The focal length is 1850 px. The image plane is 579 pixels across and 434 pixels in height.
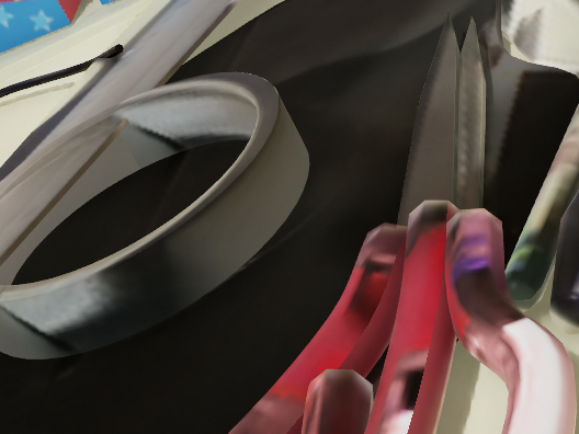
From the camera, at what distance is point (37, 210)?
1.460 feet

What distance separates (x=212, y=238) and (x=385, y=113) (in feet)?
0.200

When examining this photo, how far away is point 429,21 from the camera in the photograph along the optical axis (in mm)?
477

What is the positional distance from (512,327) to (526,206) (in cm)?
5.7

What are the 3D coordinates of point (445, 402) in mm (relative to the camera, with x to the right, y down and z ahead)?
(29, 34, 342)

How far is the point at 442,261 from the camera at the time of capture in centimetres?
35.6

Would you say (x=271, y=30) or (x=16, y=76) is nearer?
(x=271, y=30)

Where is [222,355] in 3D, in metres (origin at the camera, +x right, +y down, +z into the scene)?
(-0.014, 0.029, 0.387)

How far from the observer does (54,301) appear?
411mm

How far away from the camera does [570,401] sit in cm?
31.0

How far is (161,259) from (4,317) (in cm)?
4.1

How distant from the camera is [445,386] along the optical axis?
0.337 meters

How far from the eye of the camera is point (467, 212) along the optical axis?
1.194ft

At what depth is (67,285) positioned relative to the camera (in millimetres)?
408

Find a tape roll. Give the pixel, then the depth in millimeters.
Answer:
(241,104), 460 millimeters

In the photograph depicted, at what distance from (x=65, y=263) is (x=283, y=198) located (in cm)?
6.7
